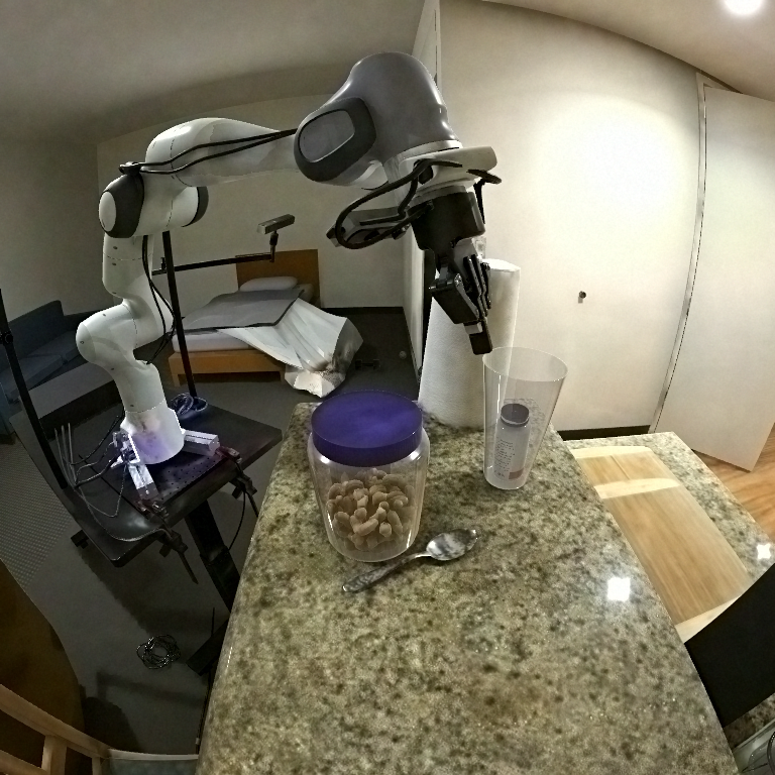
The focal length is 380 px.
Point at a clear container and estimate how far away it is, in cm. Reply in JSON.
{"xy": [380, 504], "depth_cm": 35.7}
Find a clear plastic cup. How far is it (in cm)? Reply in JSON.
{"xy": [523, 431], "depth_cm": 45.6}
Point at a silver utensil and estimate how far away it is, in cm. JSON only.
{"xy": [456, 544], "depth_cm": 43.3}
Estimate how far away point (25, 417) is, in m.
1.092
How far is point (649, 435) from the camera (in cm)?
82.3
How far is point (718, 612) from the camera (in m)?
0.351
